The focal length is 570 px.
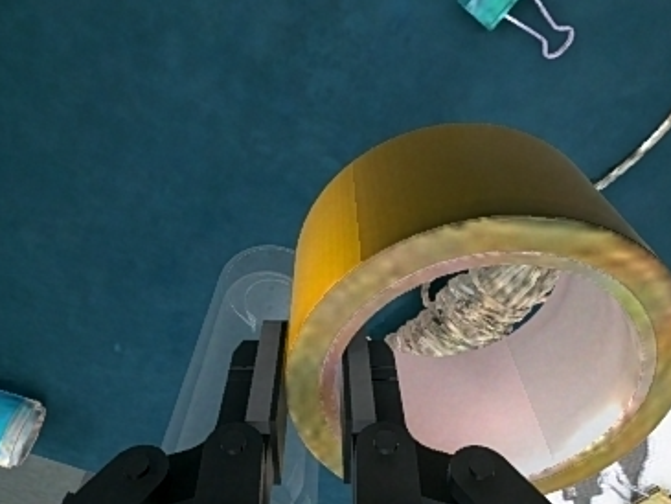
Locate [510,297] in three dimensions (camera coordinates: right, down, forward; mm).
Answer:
(94, 25, 308)

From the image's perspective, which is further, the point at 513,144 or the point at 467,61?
the point at 467,61

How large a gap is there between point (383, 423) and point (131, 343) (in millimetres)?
293

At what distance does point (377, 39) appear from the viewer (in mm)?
275

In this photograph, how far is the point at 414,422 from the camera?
0.590 feet

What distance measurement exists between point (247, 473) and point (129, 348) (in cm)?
29.3

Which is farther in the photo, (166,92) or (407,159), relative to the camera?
(166,92)

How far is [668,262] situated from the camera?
334 mm

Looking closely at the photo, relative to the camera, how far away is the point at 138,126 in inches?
11.70

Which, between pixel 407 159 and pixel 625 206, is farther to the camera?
pixel 625 206

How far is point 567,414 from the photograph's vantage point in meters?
0.165

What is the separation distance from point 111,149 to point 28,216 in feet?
0.226

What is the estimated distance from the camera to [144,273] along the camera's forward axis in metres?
0.343

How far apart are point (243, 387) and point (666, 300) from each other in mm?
98

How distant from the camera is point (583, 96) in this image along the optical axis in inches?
11.32

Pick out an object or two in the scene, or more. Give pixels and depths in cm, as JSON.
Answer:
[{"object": "long thin cord", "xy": [613, 175], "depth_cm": 30.2}, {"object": "tape roll", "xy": [636, 332], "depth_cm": 13.4}]

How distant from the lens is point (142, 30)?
27.4 cm

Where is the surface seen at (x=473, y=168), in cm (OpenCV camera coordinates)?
(3.2, -2.0, 13.6)
